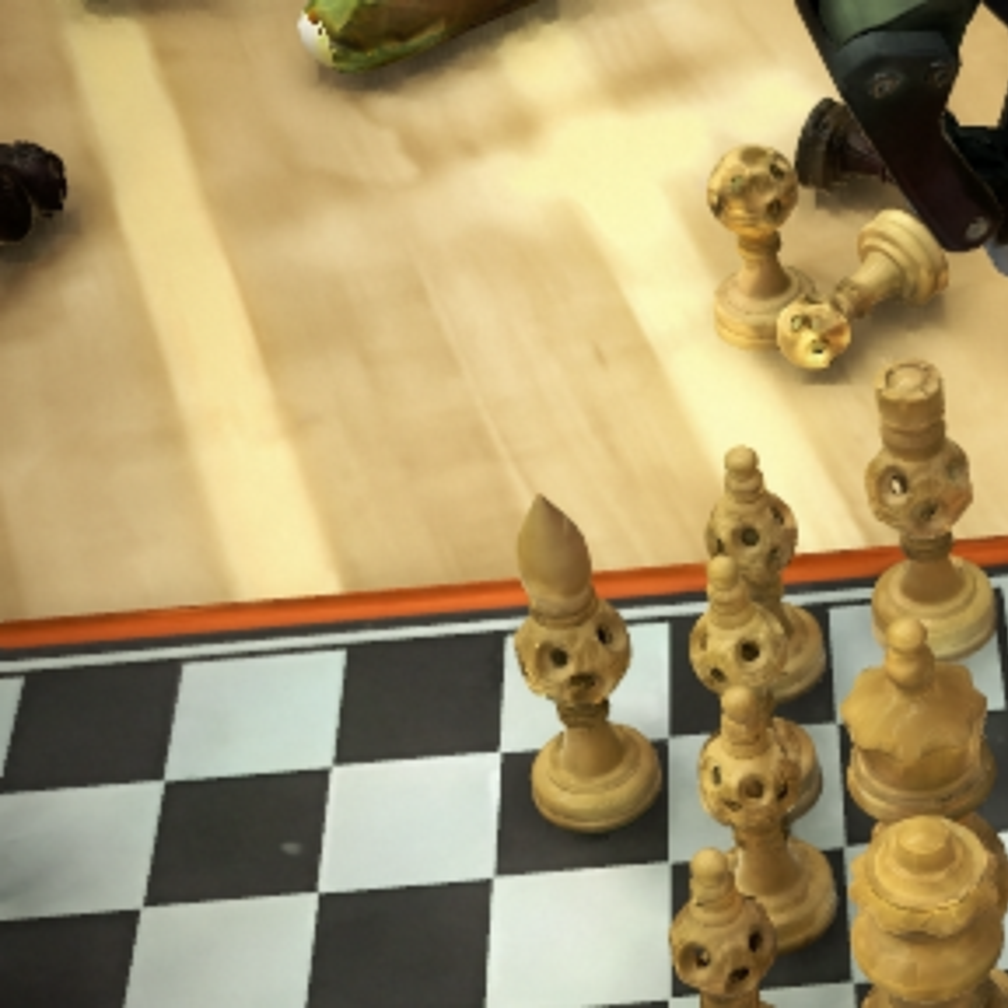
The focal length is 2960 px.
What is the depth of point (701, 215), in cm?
89.2
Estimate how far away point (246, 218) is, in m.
0.906
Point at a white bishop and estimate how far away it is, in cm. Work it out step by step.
Pixel: (596, 785)
Opposite edges: (522, 669), (633, 655)
Size in the image = √((633 - 522)² + (669 - 655)²) = 112 px
Physical size ≈ 2.5 cm
Distance = focal length × physical size / size in the image = 2960 × 2.5 / 112 = 66.1 cm
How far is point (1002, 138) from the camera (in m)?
0.553
